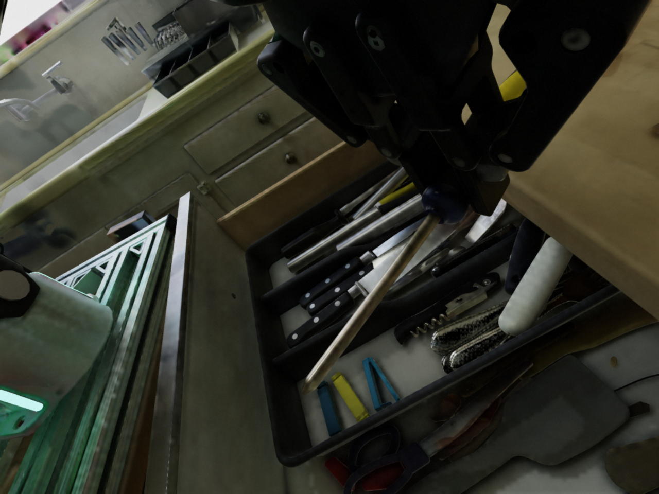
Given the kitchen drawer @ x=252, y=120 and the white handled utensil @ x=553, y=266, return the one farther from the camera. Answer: The kitchen drawer
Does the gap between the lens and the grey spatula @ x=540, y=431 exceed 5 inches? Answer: Yes
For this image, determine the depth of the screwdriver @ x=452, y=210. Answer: 6.3 inches
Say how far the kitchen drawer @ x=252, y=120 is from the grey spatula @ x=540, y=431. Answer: 36.7 inches
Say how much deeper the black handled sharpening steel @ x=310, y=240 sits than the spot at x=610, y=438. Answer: 11.2 inches
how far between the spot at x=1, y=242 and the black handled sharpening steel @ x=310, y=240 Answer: 39.0 inches
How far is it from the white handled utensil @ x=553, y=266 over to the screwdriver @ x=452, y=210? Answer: 8.8 inches
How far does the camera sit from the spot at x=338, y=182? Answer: 22.7 inches
